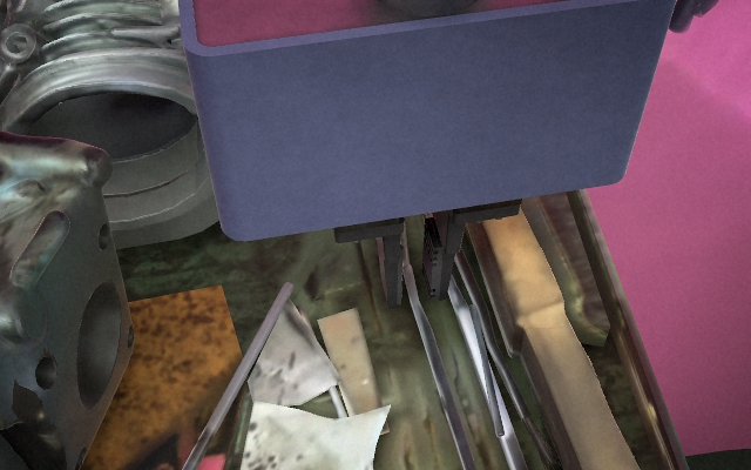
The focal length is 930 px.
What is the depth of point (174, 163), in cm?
41.0
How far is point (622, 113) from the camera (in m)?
0.310
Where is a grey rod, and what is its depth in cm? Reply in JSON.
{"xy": [196, 458], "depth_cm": 35.2}
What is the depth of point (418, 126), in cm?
29.6
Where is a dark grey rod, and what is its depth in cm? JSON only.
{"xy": [450, 408], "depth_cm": 36.7}
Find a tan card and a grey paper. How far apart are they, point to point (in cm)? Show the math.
Tan card: pixel (350, 337), depth ~ 39.1 cm
Grey paper: pixel (285, 367), depth ~ 38.2 cm
Gap in the image plane ~ 2.9 cm
Depth gap = 39.1 - 38.2 = 0.9 cm
Total distance = sqrt(gap in the image plane**2 + depth gap**2) = sqrt(2.9**2 + 0.9**2) = 3.0 cm
